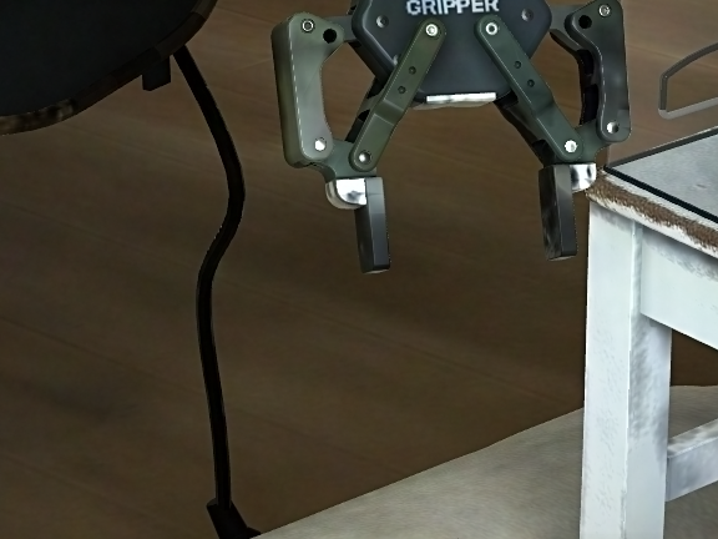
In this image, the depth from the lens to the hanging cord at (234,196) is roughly 6.7 ft.
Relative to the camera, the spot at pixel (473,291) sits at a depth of 10.9 ft.
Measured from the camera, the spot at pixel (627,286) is 5.4 ft away.
